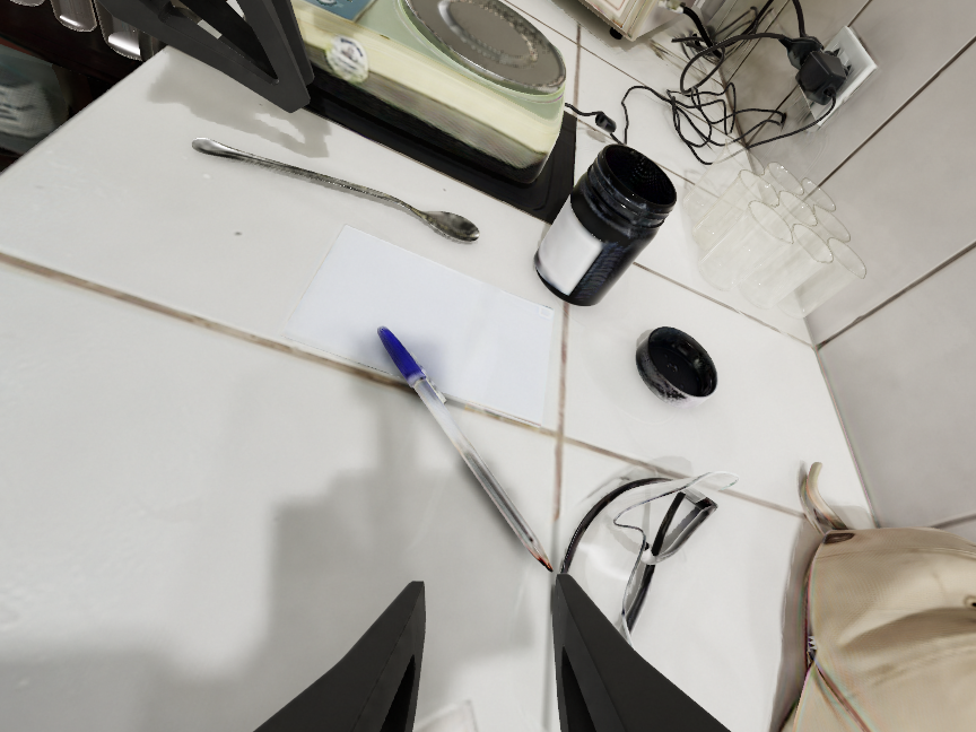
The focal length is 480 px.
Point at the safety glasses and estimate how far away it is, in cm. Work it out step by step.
Location: (597, 551)
Opposite edges: (594, 506), (673, 554)
Size in pixels = sqrt((673 - 594)**2 + (554 - 506)**2) = 92 px
Physical size ~ 5.0 cm
Depth = focal length * physical size / size in pixels = 480 * 5.0 / 92 = 26.1 cm
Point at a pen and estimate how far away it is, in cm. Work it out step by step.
Location: (444, 417)
Opposite edges: (418, 380), (552, 571)
Size in pixels = sqrt((552 - 418)**2 + (571 - 380)**2) = 233 px
Physical size ~ 12.1 cm
Depth = focal length * physical size / size in pixels = 480 * 12.1 / 233 = 24.9 cm
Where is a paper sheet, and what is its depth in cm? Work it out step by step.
Location: (423, 308)
Opposite edges: (313, 280), (547, 362)
Size in pixels = sqrt((547 - 313)**2 + (362 - 280)**2) = 248 px
Physical size ~ 14.8 cm
Depth = focal length * physical size / size in pixels = 480 * 14.8 / 248 = 28.6 cm
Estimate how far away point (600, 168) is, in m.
0.293
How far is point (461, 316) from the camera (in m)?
0.305
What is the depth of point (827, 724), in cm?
23.9
